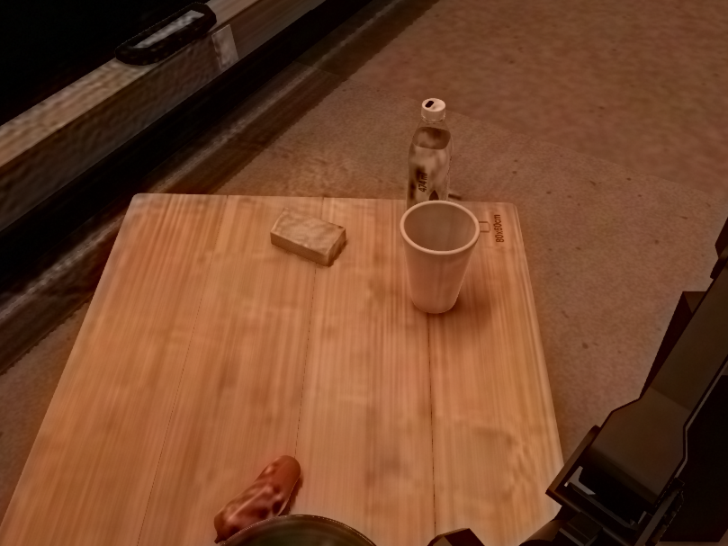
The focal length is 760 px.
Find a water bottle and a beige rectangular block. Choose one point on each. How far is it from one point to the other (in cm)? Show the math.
Water bottle: pixel (432, 155), depth ≈ 100.6 cm
Beige rectangular block: pixel (312, 246), depth ≈ 105.9 cm
Gap across the image ≈ 20.4 cm
Depth gap = 105.9 − 100.6 = 5.3 cm
Total distance = √(gap across the image² + depth gap²) = √(20.4² + 5.3²) = 21.1 cm
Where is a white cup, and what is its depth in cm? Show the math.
Location: (442, 246)
Edge pixels: (413, 303), (449, 201)
Span in pixels = √((449 − 413)² + (303 − 201)²) = 108 px
Actual span ≈ 14.4 cm
Depth = focal length × actual span / span in pixels = 760 × 14.4 / 108 = 101.3 cm
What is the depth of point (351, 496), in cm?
80.9
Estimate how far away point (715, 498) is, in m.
1.129
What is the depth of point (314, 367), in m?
0.935
